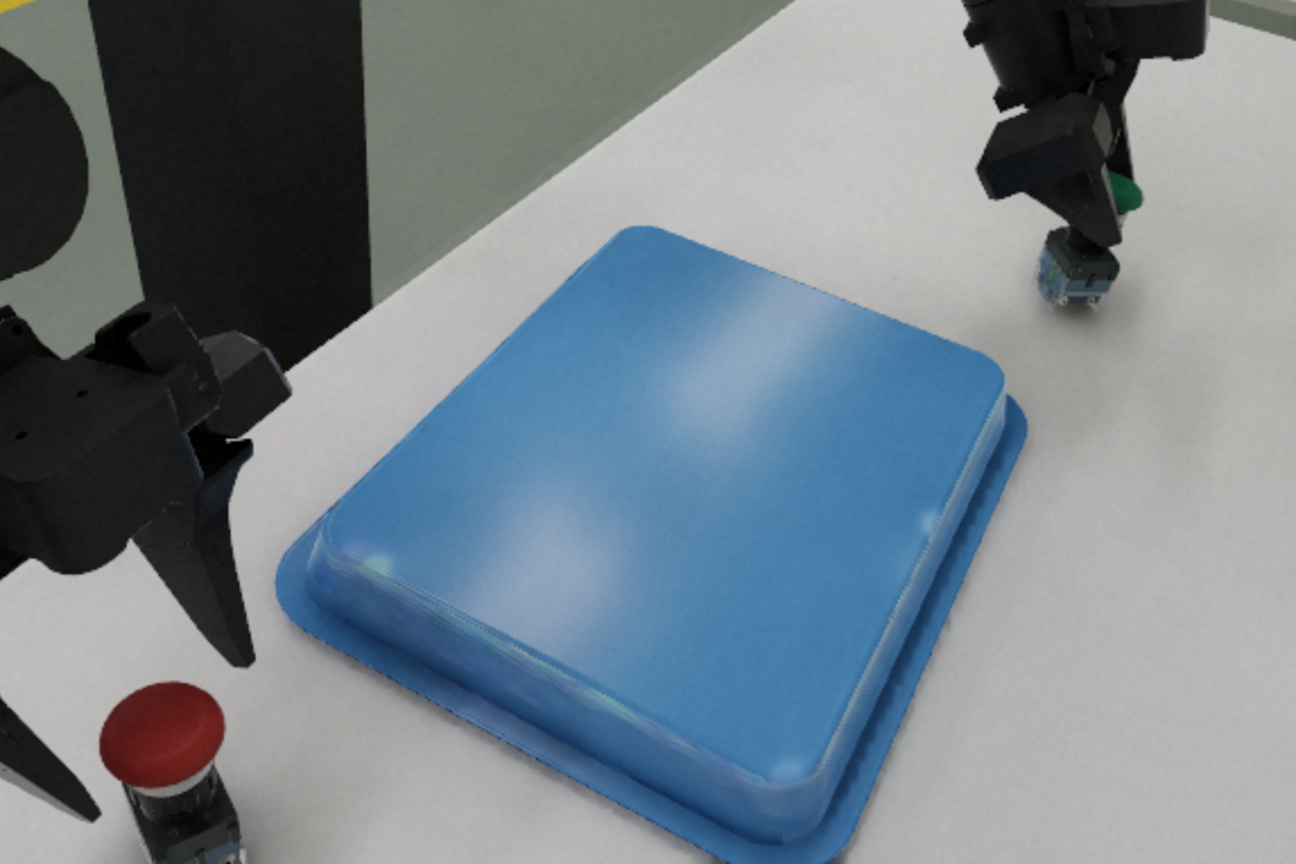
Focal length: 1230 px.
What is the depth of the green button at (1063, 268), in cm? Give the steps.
Actual size ≈ 4.7 cm
Edges: (1038, 256), (1108, 291)
Size in pixels = sqrt((1108 - 1038)^2 + (291 - 256)^2) = 78 px
Depth = focal length * actual size / size in pixels = 1230 * 4.7 / 78 = 74.1 cm
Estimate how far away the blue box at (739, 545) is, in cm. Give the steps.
Actual size ≈ 25.1 cm
Edges: (452, 390), (931, 650)
Size in pixels = sqrt((931 - 452)^2 + (650 - 390)^2) = 545 px
Depth = focal length * actual size / size in pixels = 1230 * 25.1 / 545 = 56.6 cm
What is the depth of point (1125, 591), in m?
0.586
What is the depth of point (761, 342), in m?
0.647
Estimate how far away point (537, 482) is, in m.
0.558
